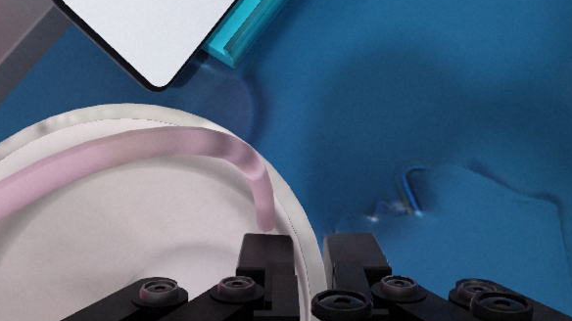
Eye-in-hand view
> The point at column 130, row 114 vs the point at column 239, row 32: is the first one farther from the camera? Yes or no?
No.
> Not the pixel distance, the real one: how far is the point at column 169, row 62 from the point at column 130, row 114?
Around 237 mm, point to point.
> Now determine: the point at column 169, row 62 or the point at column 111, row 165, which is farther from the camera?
It would be the point at column 169, row 62.
